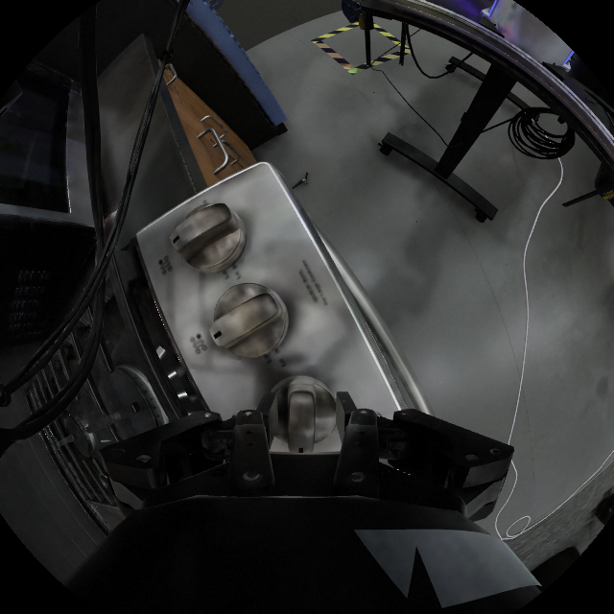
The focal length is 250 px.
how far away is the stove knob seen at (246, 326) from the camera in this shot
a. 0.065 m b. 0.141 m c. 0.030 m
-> b
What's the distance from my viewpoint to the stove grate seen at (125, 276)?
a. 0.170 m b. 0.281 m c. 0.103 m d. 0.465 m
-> a
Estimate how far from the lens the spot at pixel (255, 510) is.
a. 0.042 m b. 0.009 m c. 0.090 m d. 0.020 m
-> d
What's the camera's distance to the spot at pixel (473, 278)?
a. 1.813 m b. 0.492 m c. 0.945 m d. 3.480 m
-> c
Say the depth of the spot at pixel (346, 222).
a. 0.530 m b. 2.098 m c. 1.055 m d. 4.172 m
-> c
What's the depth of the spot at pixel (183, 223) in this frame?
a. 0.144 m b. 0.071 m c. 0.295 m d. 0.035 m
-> a
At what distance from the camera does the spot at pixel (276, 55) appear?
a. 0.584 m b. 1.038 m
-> b
